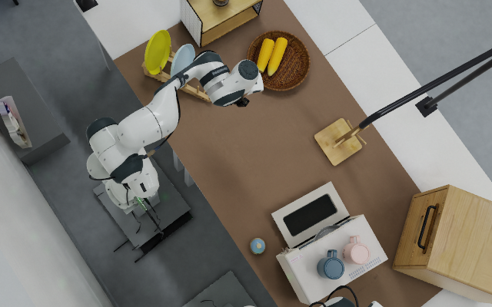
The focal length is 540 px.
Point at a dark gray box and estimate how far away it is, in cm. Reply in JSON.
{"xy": [35, 126], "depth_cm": 276.3}
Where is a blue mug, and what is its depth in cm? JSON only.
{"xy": [336, 272], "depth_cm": 196.1}
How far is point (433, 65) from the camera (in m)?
3.325
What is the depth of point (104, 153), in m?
1.628
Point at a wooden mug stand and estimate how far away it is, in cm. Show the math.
Location: (334, 136)
Edge pixels: (334, 122), (355, 152)
Size in the image = √((355 - 334)² + (152 - 122)²) = 37 px
Real size ≈ 16.0 cm
Depth = focal length · real size / size in the image = 540 · 16.0 / 37 = 233.5 cm
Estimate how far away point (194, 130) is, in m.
2.292
